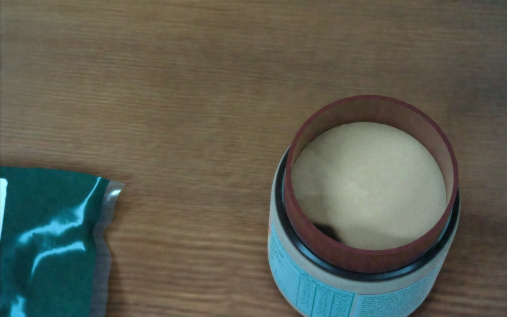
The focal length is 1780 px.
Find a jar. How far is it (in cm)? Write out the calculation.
Location: (380, 203)
Endpoints: (270, 205), (460, 205)
Size in pixels = 460 − 270 = 190 px
Physical size ≈ 6.6 cm
Depth = focal length × physical size ÷ size in pixels = 1780 × 6.6 ÷ 190 = 61.8 cm
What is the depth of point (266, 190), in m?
0.694
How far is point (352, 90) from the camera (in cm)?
71.2
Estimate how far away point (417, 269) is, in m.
0.615
